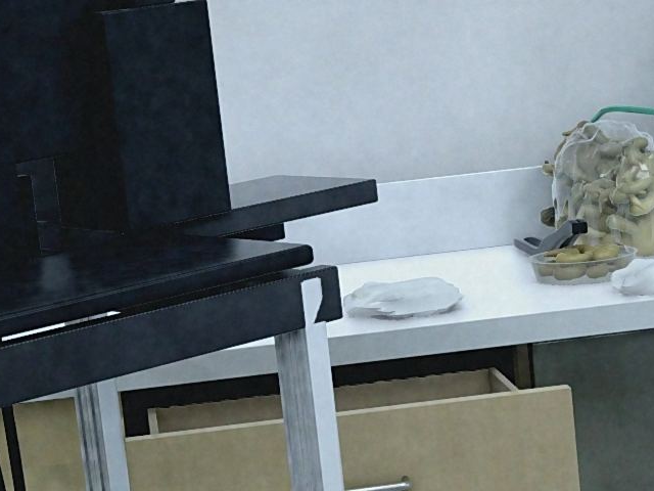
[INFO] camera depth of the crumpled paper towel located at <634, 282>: 2.42 m
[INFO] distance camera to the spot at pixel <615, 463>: 2.43 m
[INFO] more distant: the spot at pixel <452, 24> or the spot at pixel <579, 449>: the spot at pixel <452, 24>
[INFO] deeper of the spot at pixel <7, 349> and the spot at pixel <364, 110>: the spot at pixel <364, 110>
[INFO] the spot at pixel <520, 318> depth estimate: 2.38 m
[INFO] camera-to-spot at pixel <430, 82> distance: 2.94 m
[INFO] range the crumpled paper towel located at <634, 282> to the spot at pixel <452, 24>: 0.64 m
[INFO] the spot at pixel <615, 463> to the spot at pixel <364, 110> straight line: 0.72 m
